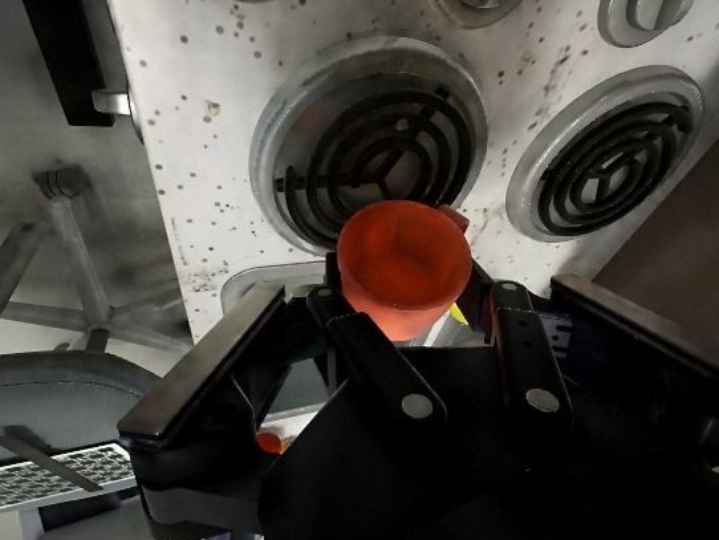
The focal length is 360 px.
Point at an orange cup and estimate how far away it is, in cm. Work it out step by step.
Pixel: (407, 291)
Edges: (404, 200), (404, 340)
Apparent span = 340 - 200 = 140 px
Physical span ≈ 6.2 cm
Depth = focal length · physical span / apparent span = 360 · 6.2 / 140 = 15.9 cm
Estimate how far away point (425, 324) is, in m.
0.144
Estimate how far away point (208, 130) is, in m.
0.166
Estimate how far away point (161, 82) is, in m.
0.148
